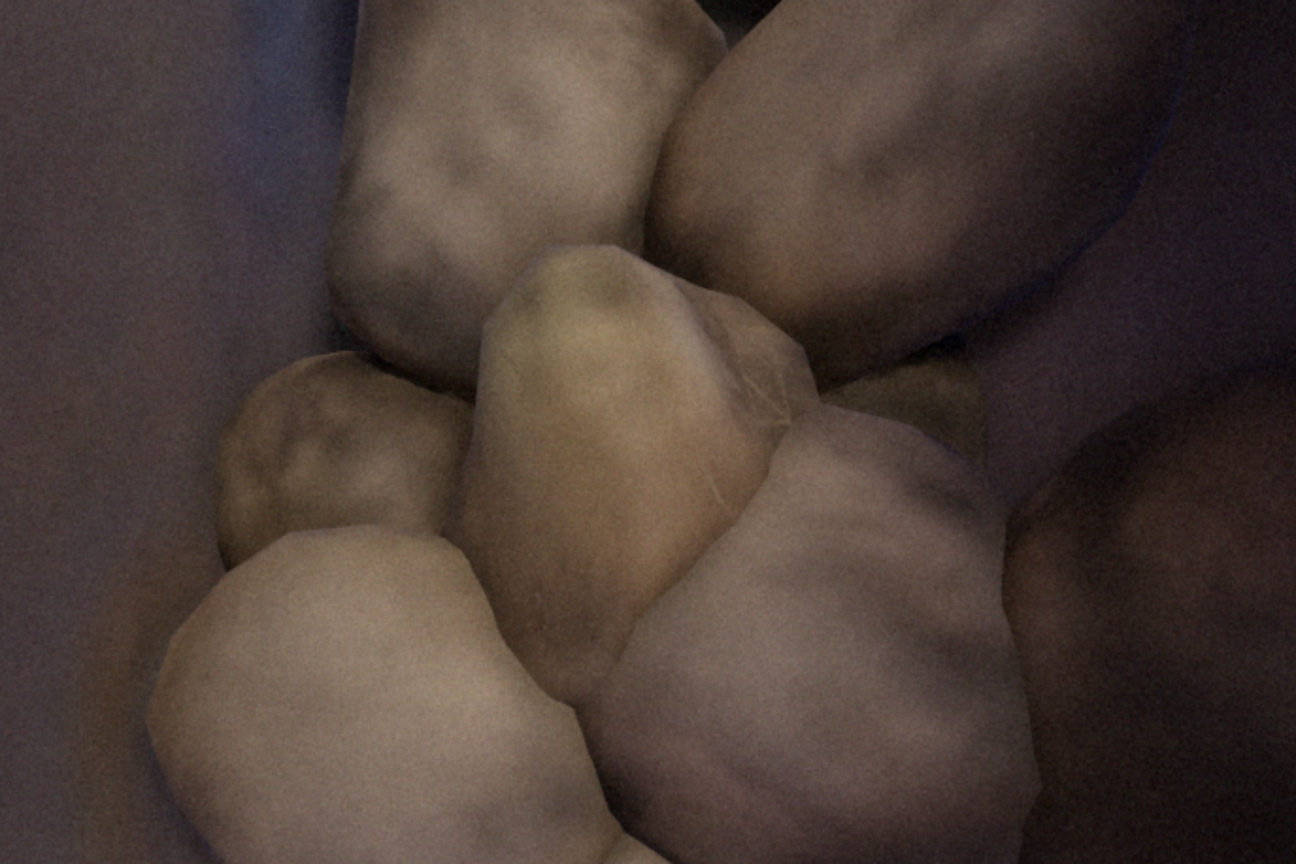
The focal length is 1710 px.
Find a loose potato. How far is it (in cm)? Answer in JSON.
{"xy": [610, 417], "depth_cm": 15.6}
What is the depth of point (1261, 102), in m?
0.191
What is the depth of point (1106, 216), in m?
0.173
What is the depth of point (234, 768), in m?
0.172
